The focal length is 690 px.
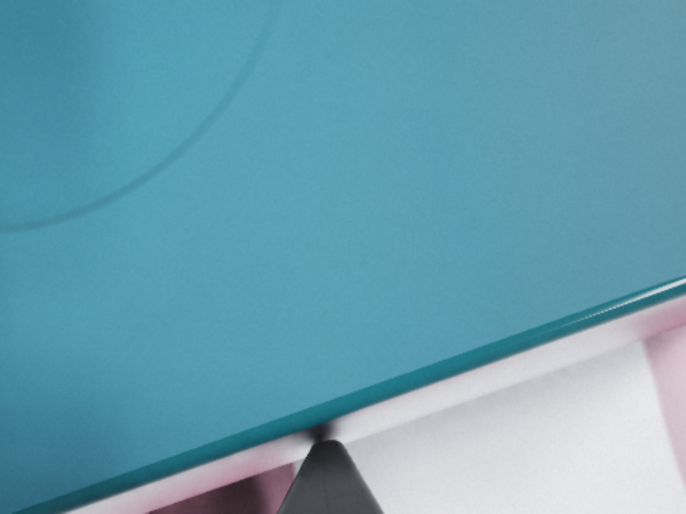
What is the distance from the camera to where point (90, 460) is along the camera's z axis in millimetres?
81

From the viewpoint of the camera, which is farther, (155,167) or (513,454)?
(513,454)

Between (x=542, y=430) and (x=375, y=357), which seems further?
(x=542, y=430)

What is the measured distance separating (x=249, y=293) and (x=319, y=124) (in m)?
0.023

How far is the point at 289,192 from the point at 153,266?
2.0 centimetres

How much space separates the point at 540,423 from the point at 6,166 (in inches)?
4.24

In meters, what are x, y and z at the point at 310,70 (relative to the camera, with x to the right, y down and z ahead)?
(-0.004, -0.024, 0.090)

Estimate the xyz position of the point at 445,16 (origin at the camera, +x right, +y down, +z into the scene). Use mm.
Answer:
(13, -31, 89)

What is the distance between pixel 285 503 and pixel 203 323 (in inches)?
0.95

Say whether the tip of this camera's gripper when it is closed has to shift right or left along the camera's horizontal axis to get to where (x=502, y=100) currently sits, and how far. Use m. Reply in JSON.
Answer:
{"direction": "right", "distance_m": 0.022}

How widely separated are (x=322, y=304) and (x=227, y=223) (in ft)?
0.053

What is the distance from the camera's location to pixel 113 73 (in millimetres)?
95

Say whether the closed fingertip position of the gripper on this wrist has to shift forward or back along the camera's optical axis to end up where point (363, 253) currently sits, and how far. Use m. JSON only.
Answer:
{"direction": "back", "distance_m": 0.029}

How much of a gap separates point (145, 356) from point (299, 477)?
0.027 m

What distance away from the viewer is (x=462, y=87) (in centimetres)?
8.6

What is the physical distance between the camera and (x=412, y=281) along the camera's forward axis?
0.081 m

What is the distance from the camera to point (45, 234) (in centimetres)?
9.0

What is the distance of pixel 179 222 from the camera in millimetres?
87

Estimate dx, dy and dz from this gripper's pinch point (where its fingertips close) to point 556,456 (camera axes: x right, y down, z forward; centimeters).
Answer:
(4.4, 0.4, 2.6)

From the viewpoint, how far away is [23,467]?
82 mm

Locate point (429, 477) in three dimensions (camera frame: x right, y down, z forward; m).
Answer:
(0.017, 0.044, 0.140)

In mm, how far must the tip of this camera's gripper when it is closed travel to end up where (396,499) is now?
34

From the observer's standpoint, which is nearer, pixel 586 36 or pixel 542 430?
pixel 586 36

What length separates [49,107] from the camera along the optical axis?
3.76 inches

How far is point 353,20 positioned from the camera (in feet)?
0.297
